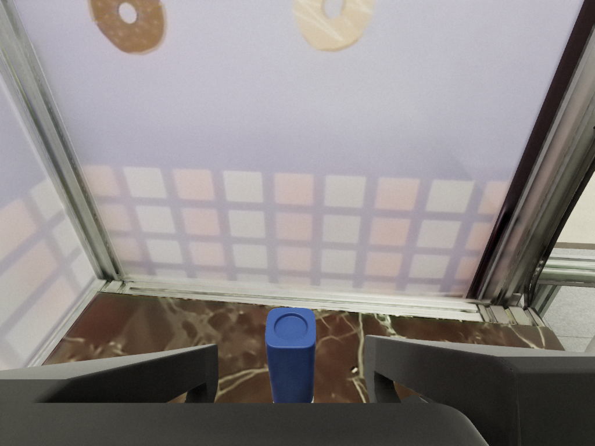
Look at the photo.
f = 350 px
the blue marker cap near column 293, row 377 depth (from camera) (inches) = 4
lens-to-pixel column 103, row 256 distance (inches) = 23
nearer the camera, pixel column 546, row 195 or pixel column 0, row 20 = pixel column 0, row 20
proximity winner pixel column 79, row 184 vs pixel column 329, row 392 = pixel column 329, row 392
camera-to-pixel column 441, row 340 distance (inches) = 19
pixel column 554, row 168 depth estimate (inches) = 18
